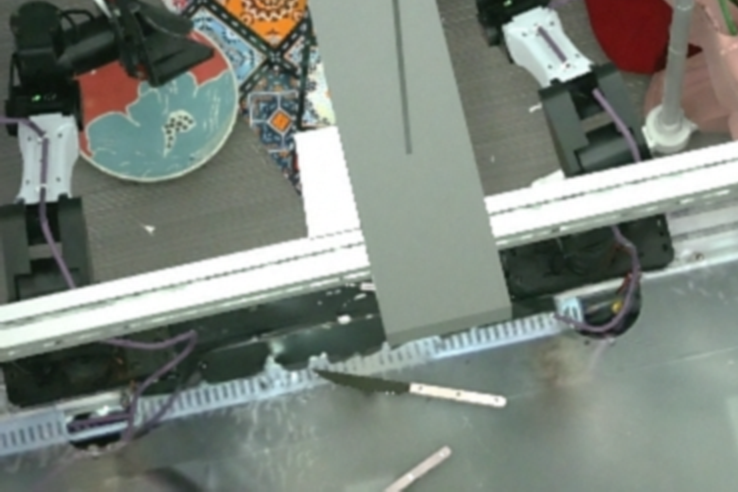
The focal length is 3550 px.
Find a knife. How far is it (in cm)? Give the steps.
Position in the image: (459, 397)
Endpoints: (320, 376), (505, 403)
Apparent span = √((505 - 320)² + (403 - 376)²) = 187 px
Physical span ≈ 22.3 cm
Distance = focal length · physical span / apparent span = 3550 · 22.3 / 187 = 423.3 cm
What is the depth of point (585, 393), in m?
4.225
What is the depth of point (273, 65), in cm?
437.0
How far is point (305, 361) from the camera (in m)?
4.226
